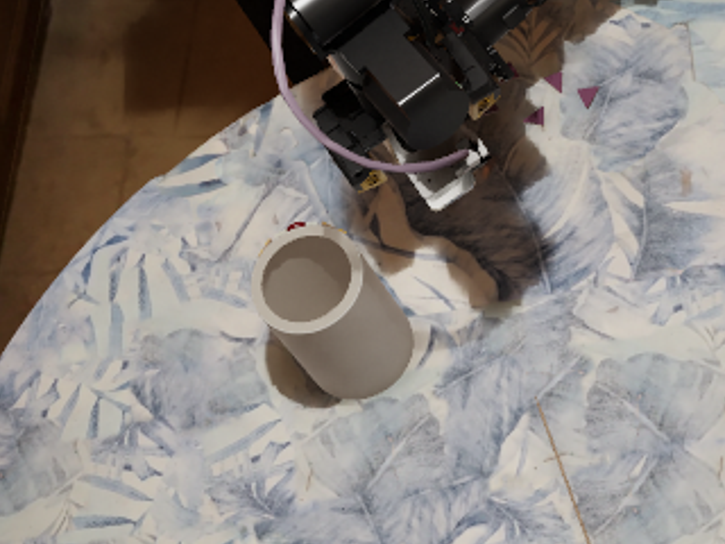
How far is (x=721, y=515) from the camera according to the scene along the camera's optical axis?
199.5 cm

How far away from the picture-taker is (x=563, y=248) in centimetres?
213.5

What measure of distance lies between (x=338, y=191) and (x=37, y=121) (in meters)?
1.137

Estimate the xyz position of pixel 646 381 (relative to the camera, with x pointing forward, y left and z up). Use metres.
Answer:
(2.061, -0.234, -0.090)

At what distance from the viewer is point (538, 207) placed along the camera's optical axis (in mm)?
2158

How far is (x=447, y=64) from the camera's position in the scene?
1.947m

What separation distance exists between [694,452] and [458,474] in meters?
0.197

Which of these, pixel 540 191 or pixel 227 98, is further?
pixel 227 98

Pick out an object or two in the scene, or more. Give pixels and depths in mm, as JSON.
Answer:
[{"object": "tumbler", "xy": [318, 282], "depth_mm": 2127}]

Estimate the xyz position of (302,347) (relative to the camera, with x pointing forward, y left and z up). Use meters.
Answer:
(2.036, 0.049, -0.062)

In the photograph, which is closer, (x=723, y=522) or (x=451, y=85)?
(x=451, y=85)

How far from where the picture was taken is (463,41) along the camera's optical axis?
1.992 meters

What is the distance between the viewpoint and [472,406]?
6.887 feet

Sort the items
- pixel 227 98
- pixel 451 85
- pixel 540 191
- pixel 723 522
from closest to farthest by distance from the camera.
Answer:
pixel 451 85, pixel 723 522, pixel 540 191, pixel 227 98

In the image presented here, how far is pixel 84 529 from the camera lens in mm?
2161

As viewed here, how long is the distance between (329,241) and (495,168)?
0.655 feet

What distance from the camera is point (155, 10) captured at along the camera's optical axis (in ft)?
10.814

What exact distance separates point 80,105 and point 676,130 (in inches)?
50.87
